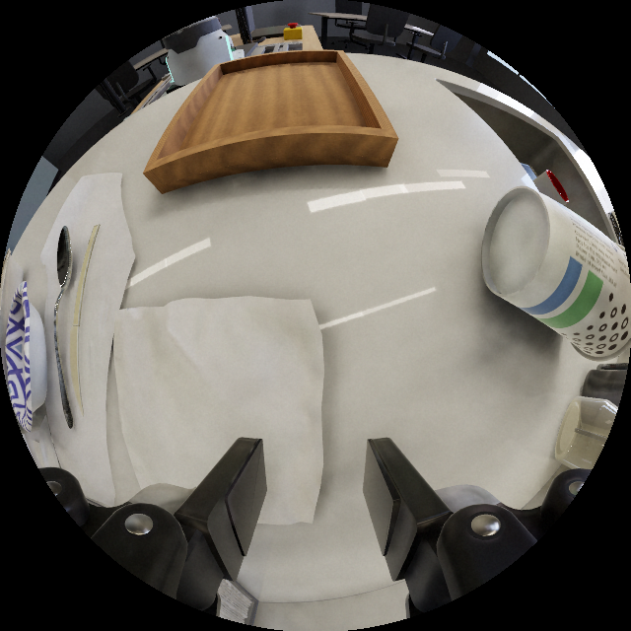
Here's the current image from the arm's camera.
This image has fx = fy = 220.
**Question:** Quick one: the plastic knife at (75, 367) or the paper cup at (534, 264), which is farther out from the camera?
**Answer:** Of the paper cup at (534, 264) and the plastic knife at (75, 367), the one sitting further away is the plastic knife.

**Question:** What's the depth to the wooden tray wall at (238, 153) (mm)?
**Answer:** The distance from the camera to the wooden tray wall at (238, 153) comes out to 91 millimetres.

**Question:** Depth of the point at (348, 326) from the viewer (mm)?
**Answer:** The estimated depth of the point at (348, 326) from the camera is 96 millimetres.

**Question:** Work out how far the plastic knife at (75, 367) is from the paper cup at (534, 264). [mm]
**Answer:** The distance from the plastic knife at (75, 367) to the paper cup at (534, 264) is 282 millimetres.

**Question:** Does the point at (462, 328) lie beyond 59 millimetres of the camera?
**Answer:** Yep

